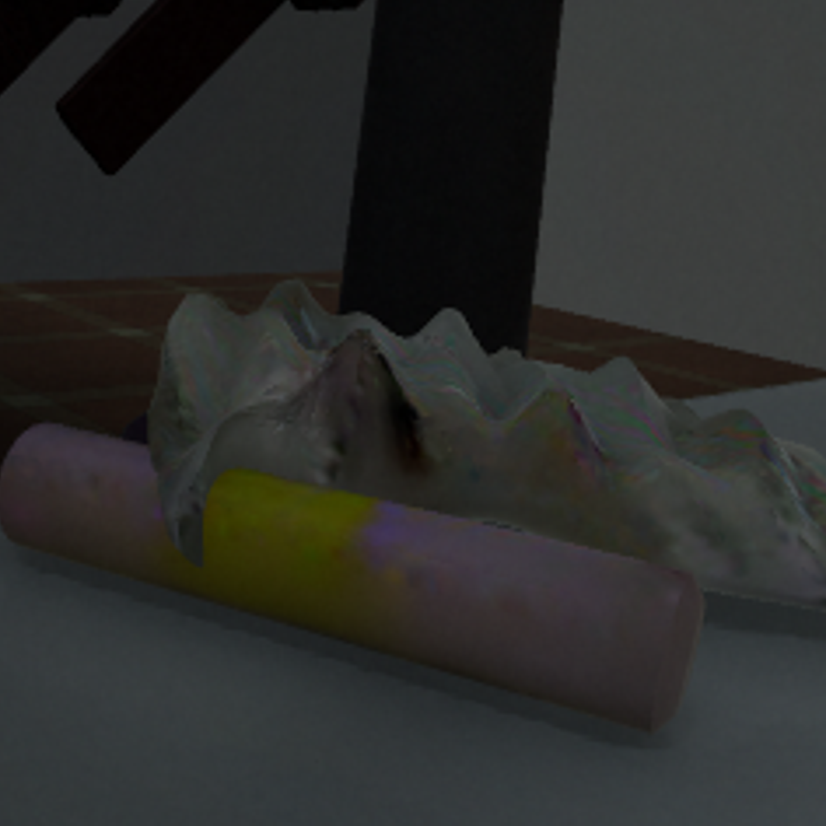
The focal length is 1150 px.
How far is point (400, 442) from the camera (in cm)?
28.0
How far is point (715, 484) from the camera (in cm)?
26.0
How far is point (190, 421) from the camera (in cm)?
26.9
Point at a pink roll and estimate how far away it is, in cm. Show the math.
Location: (348, 568)
Opposite edges: (329, 639), (364, 497)
Size in the image = sqrt((364 - 329)^2 + (639 - 497)^2) = 146 px
Physical size: about 3.0 cm
Depth = focal length * physical size / size in the image = 1150 * 3.0 / 146 = 23.6 cm
